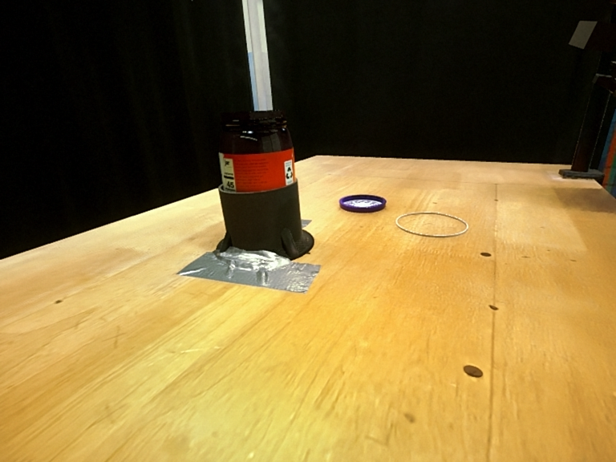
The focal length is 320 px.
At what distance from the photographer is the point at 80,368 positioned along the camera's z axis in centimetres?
18.8

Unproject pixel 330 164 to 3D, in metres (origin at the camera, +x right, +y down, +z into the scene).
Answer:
(0.053, -0.160, 0.777)

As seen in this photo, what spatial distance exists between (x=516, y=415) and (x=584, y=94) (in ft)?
2.926

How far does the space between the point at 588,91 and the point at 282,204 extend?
2.773ft

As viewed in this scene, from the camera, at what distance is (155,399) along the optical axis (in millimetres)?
166

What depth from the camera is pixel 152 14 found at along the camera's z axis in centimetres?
70.7

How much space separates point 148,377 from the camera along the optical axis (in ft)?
0.590

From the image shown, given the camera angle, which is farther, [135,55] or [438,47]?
[438,47]

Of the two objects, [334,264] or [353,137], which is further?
[353,137]

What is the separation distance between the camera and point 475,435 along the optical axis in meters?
0.141

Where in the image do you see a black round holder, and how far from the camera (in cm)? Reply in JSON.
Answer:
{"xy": [277, 222], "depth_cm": 30.1}

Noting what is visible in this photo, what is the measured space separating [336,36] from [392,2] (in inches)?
6.32

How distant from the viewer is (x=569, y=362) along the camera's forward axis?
0.178 m

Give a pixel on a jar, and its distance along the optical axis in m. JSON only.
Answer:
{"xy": [254, 164], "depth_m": 0.280}

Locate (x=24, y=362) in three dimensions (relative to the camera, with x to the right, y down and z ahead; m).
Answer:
(-0.172, 0.080, 0.195)

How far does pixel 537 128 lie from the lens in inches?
30.80

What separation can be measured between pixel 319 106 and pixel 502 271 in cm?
79.3

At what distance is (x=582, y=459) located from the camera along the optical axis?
13.0 cm

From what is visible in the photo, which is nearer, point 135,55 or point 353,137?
point 135,55
